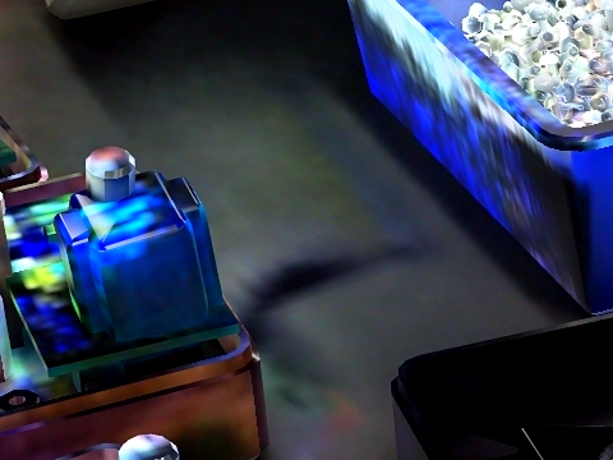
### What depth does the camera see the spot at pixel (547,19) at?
The camera is 0.514 m from the spot at pixel (547,19).

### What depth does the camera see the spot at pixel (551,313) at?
The camera is 0.447 m from the spot at pixel (551,313).

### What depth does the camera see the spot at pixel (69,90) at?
The camera is 0.542 m from the spot at pixel (69,90).

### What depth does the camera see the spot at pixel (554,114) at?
The camera is 0.478 m from the spot at pixel (554,114).

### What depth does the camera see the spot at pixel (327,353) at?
The camera is 0.443 m from the spot at pixel (327,353).

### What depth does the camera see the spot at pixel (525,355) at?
The camera is 0.404 m from the spot at pixel (525,355).

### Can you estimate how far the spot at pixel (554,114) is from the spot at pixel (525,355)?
Close to 0.085 m.

